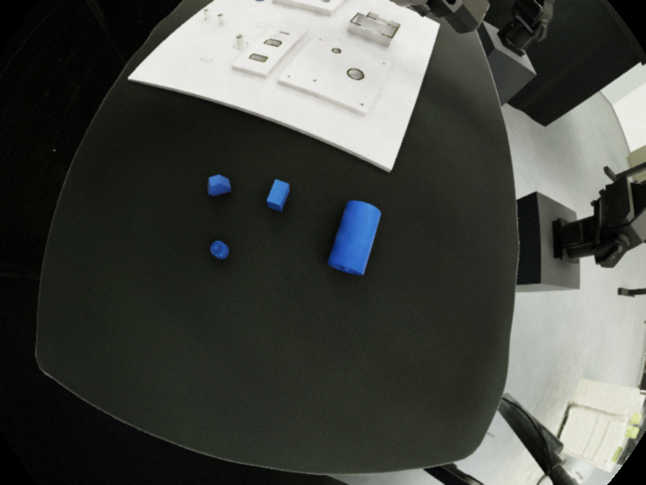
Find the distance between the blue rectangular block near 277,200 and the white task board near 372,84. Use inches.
About 7.3 in.

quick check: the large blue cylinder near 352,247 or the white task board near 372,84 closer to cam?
The large blue cylinder.

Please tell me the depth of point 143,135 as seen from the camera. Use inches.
About 9.2 in.

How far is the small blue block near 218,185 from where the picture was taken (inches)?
About 8.3 in.

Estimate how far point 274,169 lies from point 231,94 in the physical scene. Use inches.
About 4.4 in.

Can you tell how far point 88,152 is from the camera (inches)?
About 8.6 in.

